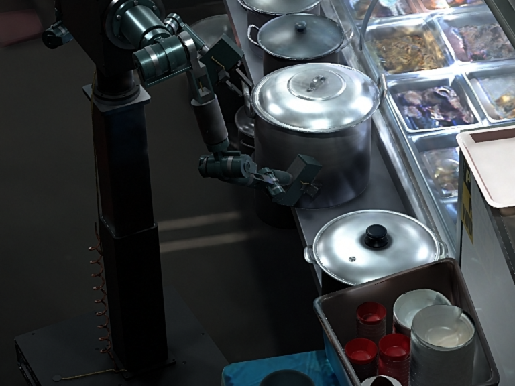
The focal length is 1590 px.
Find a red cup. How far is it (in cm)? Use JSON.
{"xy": [372, 315], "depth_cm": 408.5}
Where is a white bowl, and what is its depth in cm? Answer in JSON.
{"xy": [432, 330], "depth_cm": 388.4}
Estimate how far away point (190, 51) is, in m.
3.917
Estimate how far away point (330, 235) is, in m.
4.300
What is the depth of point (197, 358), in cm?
498.7
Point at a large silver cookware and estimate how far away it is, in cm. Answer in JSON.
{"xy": [348, 105], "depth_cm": 461.7}
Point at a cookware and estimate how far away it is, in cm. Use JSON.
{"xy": [283, 35], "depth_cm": 515.4}
